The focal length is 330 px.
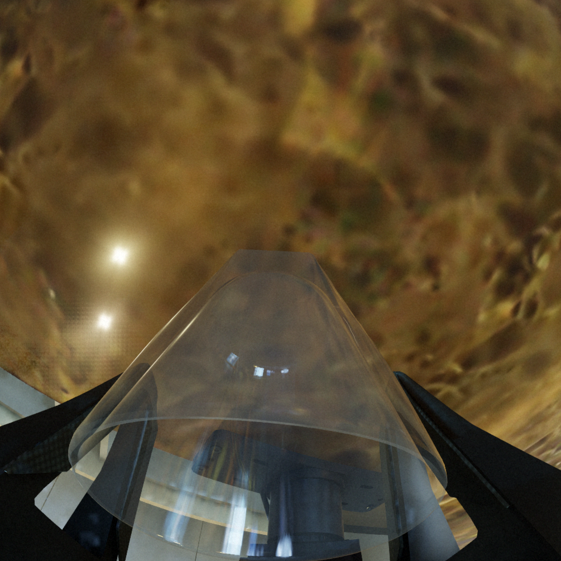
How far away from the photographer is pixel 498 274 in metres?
0.19

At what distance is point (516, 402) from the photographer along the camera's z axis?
0.836ft

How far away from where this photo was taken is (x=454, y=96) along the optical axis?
14.5 centimetres

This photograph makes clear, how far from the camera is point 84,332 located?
224 millimetres

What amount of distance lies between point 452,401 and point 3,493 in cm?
29.9

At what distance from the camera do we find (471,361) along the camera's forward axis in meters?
0.23

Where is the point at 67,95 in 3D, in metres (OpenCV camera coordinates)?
(-0.128, -0.110, 0.146)

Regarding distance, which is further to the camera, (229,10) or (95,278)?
(95,278)

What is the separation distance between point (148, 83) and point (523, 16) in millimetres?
232

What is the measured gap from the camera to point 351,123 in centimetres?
15.6

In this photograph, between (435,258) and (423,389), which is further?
(435,258)

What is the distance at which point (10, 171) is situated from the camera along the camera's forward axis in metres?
0.17

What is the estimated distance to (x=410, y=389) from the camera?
7.9 cm

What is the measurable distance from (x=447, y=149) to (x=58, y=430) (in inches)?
8.03

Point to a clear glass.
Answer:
[258, 441]

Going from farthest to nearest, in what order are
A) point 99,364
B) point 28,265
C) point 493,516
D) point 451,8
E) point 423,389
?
point 99,364, point 28,265, point 451,8, point 423,389, point 493,516

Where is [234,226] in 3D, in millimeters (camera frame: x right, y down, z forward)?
(-26, -30, 183)

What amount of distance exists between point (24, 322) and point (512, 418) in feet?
1.58
